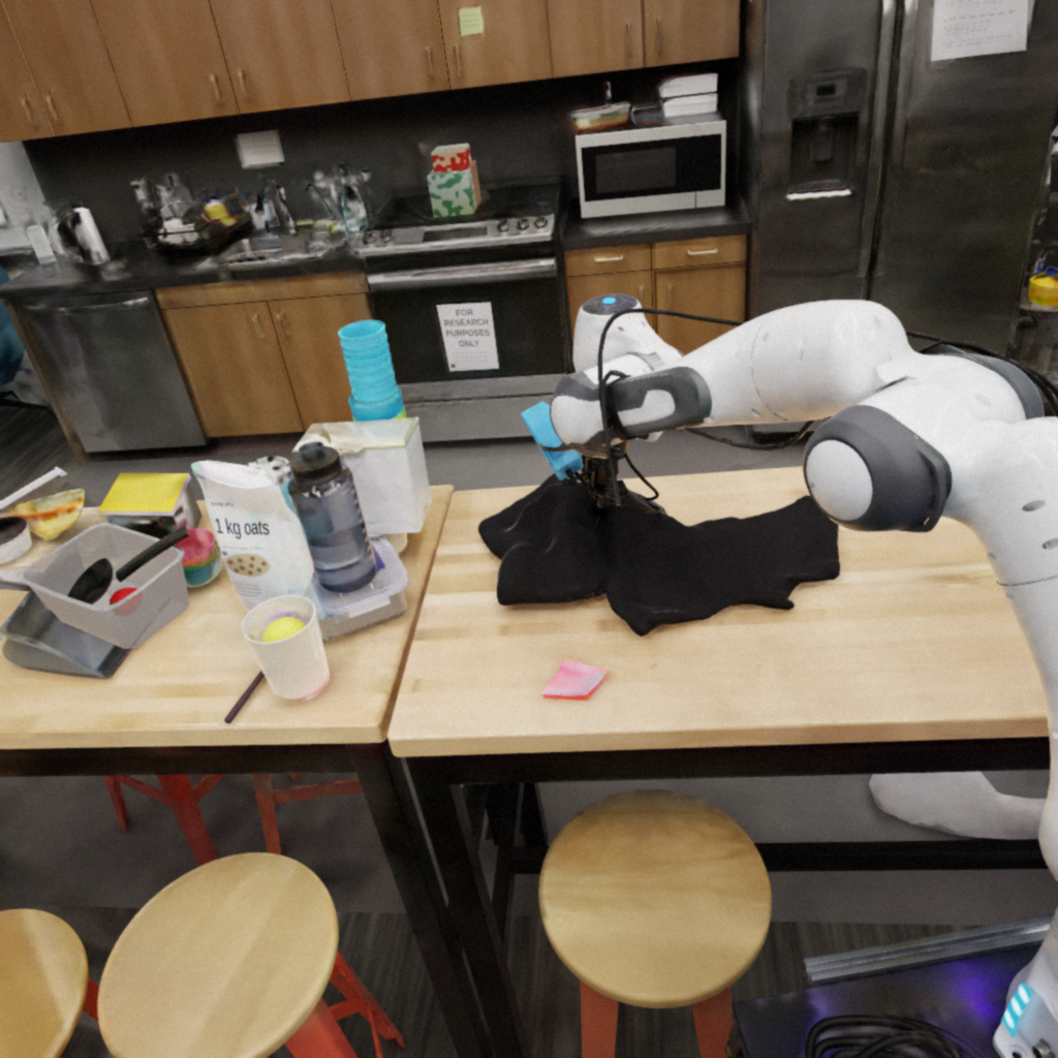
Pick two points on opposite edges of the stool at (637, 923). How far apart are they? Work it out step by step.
Physical span ≈ 30.8 cm
Endpoints: (543, 923), (769, 923)
Apparent span = 769 - 543 = 226 px
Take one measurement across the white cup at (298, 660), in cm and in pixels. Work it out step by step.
Physical span ≈ 14.6 cm
Endpoints: (268, 599), (316, 695)
Apparent span = sqrt((316 - 268)^2 + (695 - 599)^2) = 107 px
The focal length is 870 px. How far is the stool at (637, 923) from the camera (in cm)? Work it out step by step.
Distance from the camera = focal length * physical span / apparent span = 870 * 30.8 / 226 = 118.6 cm
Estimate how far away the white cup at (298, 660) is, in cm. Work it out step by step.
Distance from the camera = focal length * physical span / apparent span = 870 * 14.6 / 107 = 118.7 cm
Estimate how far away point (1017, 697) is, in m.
1.04
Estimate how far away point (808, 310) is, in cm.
77.5
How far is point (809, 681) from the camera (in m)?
1.10
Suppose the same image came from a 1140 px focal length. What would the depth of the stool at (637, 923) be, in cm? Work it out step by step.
Distance from the camera = focal length * physical span / apparent span = 1140 * 30.8 / 226 = 155.4 cm
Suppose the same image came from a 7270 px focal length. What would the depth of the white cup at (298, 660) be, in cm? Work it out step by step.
Distance from the camera = focal length * physical span / apparent span = 7270 * 14.6 / 107 = 992.0 cm
